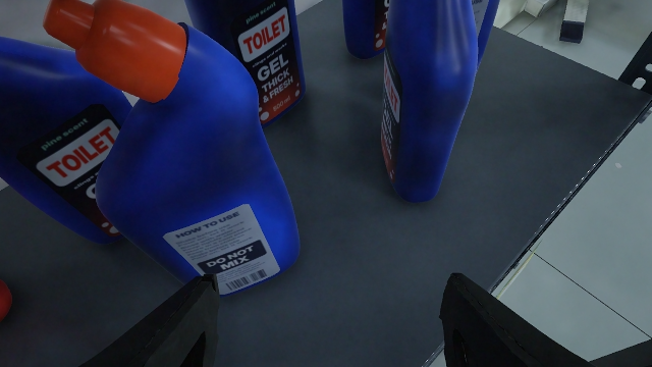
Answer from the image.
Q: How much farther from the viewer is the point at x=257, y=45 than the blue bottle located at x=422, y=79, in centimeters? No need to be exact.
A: It's 10 cm deeper.
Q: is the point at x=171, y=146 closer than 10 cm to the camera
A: No
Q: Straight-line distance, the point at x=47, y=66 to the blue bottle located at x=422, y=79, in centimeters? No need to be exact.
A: Estimated: 21 cm.
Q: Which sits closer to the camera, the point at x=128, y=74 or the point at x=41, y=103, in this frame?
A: Pretty sure it's the point at x=128, y=74.
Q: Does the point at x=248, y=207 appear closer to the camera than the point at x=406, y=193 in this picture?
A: Yes
